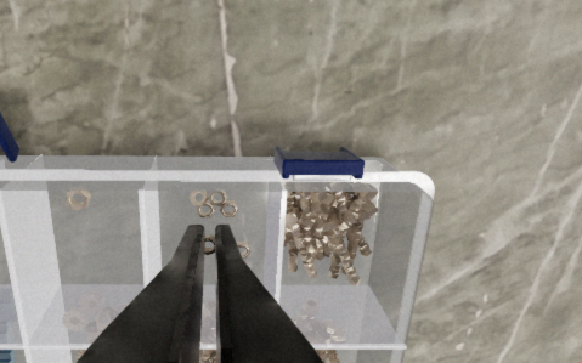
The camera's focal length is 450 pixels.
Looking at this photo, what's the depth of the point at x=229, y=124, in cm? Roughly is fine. 18 cm
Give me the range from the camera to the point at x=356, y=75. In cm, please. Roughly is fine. 18 cm
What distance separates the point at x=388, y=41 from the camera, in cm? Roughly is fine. 18 cm
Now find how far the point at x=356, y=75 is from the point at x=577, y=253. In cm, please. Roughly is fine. 14 cm
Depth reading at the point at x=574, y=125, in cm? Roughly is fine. 21 cm
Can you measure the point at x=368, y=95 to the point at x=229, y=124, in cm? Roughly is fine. 6 cm
